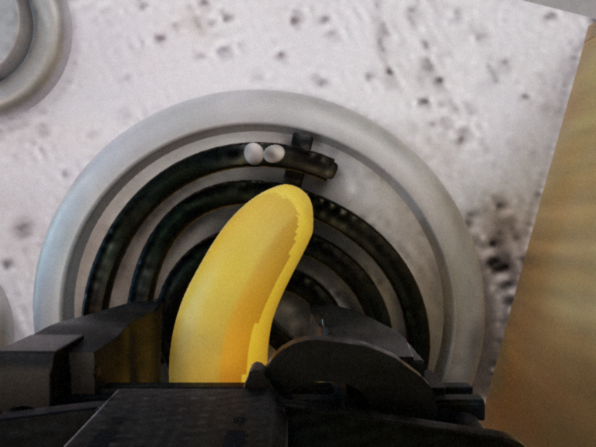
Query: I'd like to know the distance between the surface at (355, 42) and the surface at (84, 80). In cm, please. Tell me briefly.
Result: Around 8.4 cm, point to point.
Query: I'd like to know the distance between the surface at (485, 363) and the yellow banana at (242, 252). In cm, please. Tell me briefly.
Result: Around 9.4 cm, point to point.
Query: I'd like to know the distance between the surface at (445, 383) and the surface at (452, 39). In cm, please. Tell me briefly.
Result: Around 10.7 cm, point to point.
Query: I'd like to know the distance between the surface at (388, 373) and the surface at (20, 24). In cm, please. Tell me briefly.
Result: Around 14.0 cm, point to point.
